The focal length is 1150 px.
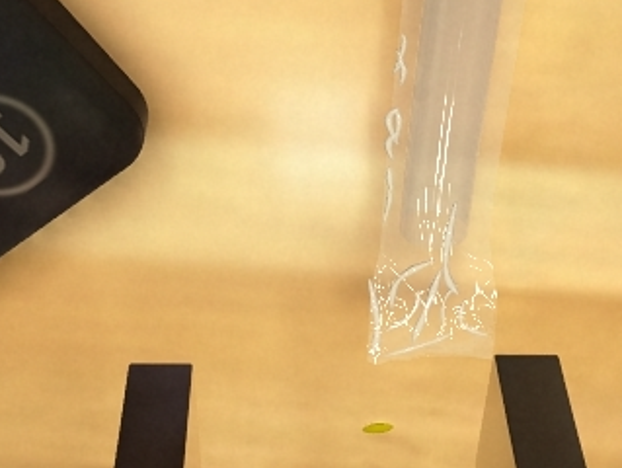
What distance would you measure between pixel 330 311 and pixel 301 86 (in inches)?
1.86

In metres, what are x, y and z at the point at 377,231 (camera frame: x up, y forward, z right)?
(0.000, 0.206, 0.012)

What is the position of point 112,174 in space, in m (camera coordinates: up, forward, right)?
(0.010, 0.187, -0.032)

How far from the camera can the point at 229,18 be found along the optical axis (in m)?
0.183

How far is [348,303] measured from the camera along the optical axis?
216 millimetres

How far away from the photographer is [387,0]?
182mm

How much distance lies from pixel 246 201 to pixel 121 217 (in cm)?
2.3

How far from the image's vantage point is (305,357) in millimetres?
223

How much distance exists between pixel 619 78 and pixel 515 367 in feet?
0.243

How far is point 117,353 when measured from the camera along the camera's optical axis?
0.729 ft

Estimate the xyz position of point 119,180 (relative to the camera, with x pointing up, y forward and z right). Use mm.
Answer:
(9, 200, -33)

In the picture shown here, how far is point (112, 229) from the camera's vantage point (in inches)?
8.09

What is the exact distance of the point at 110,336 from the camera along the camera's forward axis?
0.720ft

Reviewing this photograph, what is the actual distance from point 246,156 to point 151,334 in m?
0.044

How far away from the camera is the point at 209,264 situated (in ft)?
0.689

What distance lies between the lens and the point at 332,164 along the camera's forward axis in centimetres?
19.8

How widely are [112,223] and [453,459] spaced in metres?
0.089
